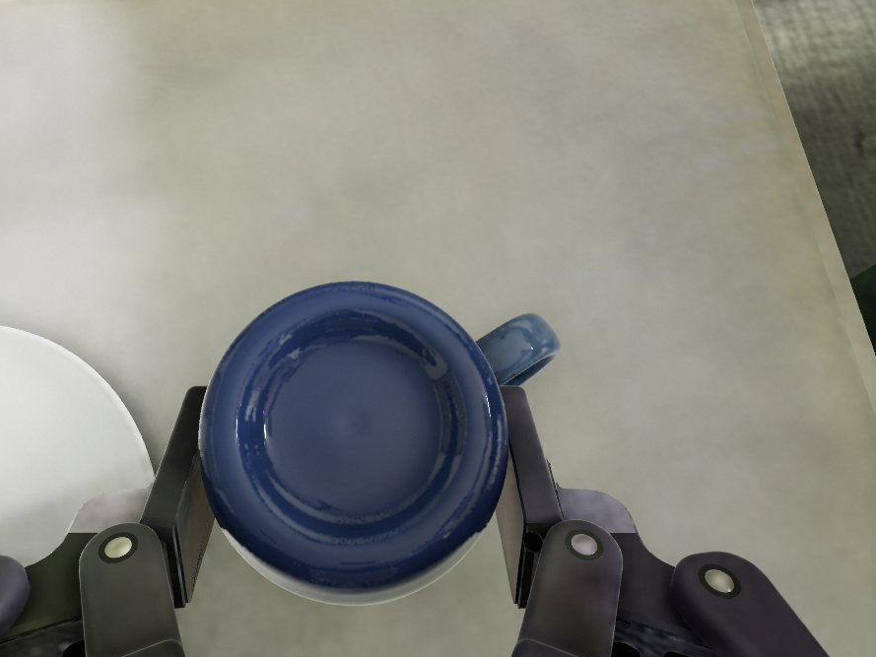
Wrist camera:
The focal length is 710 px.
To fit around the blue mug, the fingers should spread 5.5 cm.
